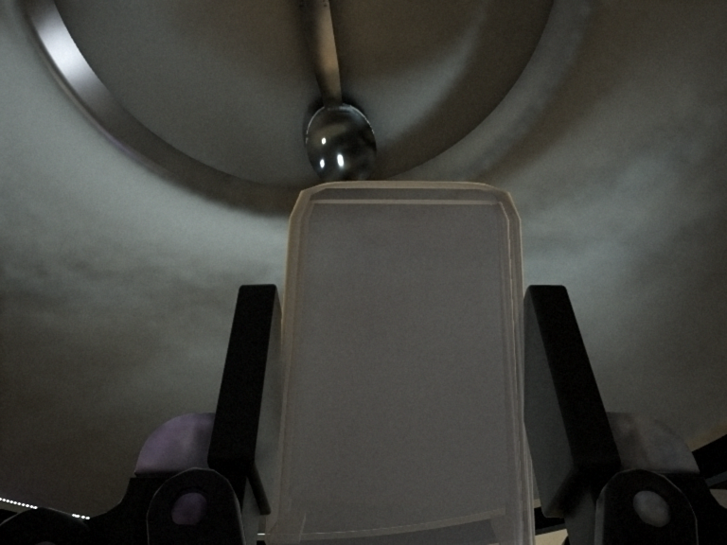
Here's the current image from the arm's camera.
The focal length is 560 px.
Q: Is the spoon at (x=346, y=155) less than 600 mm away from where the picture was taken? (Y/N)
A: Y
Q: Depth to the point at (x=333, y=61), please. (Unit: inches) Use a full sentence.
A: The camera is separated from the point at (x=333, y=61) by 8.6 in.
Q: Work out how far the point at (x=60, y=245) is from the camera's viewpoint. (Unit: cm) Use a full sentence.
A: The point at (x=60, y=245) lies at roughly 19.9 cm from the camera.
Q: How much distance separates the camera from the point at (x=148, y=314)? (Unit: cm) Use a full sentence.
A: The point at (x=148, y=314) sits 21.5 cm from the camera.
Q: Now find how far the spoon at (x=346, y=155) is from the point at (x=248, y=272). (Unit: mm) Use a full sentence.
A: From the point at (x=248, y=272) to the spoon at (x=346, y=155) it is 71 mm.
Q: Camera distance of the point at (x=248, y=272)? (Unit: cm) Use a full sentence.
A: From the lens, the point at (x=248, y=272) is about 25.2 cm away.
